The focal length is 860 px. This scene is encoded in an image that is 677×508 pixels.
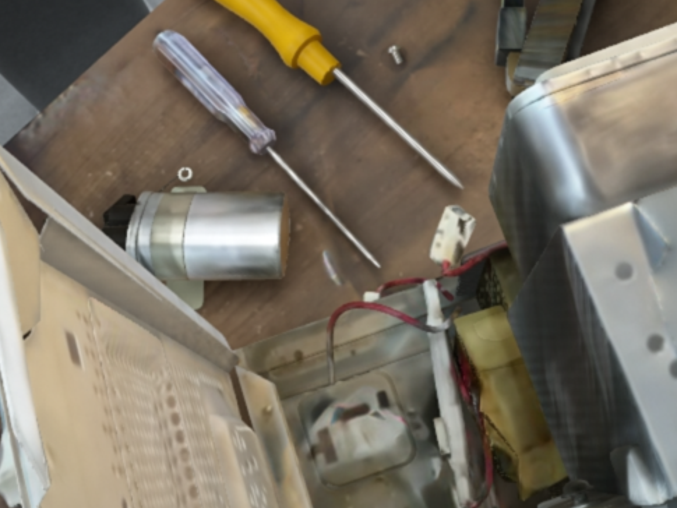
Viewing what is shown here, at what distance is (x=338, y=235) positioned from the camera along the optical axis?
17.76 inches

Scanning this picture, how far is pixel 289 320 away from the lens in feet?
1.449

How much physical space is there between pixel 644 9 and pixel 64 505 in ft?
1.367

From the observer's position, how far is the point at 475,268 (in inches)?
14.23

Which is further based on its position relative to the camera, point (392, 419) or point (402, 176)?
point (402, 176)

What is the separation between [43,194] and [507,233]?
139mm

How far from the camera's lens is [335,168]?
46.1 centimetres

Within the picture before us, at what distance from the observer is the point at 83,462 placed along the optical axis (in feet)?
0.602

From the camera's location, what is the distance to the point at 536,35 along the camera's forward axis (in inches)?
17.16

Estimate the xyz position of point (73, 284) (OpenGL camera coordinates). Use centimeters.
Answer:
(-6.6, -0.8, -21.5)

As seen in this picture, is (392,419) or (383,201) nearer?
(392,419)

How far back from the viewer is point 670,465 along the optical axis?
16.7cm

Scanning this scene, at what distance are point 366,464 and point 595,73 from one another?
0.246 metres

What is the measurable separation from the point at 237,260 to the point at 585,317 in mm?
246

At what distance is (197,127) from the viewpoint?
1.553ft

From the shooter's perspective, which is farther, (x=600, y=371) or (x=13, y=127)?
(x=13, y=127)

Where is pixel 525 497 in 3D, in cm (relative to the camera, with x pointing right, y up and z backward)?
(7.0, -9.1, -31.6)
